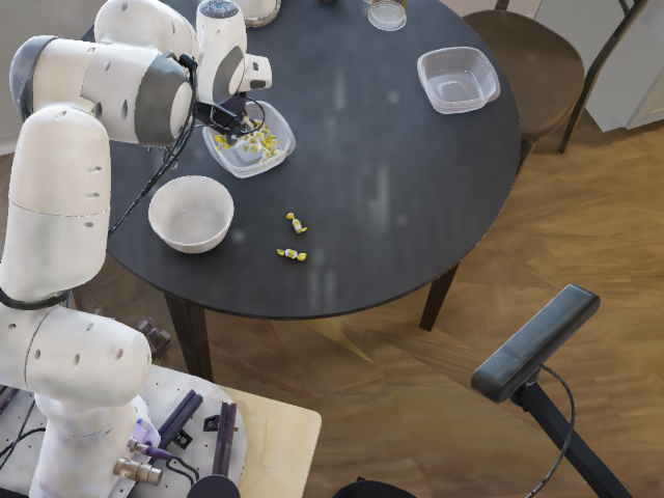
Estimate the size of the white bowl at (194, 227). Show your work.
True size ≈ 16.1 cm
Edge pixels: (164, 184), (220, 241)
Size in pixels = √((220 - 164)² + (241 - 184)²) = 80 px
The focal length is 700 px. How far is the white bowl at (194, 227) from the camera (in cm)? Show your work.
Distance = focal length · true size / size in pixels = 700 · 16.1 / 80 = 140.9 cm
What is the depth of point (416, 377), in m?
2.077
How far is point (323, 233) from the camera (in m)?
1.432
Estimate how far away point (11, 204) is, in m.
0.781
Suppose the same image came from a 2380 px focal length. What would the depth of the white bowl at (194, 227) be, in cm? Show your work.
Distance = focal length · true size / size in pixels = 2380 · 16.1 / 80 = 479.0 cm
